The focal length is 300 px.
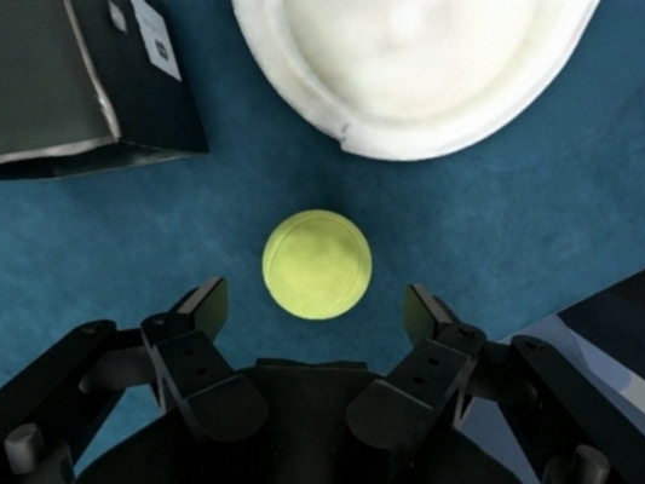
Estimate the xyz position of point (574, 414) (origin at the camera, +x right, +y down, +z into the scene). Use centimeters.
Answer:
(5.6, 3.9, 6.8)

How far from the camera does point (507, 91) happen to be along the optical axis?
181mm

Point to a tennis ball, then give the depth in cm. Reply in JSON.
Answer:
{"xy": [322, 280], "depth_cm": 15.6}

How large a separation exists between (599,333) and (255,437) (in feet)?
1.90

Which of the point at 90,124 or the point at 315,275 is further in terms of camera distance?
the point at 315,275

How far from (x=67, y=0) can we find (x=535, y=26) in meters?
0.23

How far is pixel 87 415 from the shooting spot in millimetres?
86

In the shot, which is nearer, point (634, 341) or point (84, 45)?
point (84, 45)

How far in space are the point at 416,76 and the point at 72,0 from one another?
17.0 centimetres

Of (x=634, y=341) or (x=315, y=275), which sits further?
(x=634, y=341)

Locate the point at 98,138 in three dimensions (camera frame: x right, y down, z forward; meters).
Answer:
(-0.082, -0.038, 0.110)

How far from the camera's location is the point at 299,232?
16.2cm

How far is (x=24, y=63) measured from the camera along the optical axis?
10.3cm

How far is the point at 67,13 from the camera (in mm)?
100

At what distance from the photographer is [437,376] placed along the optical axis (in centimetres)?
7.1

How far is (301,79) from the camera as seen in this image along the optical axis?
0.574ft

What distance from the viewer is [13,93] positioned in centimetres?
10.6

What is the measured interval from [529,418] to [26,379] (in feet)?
0.45
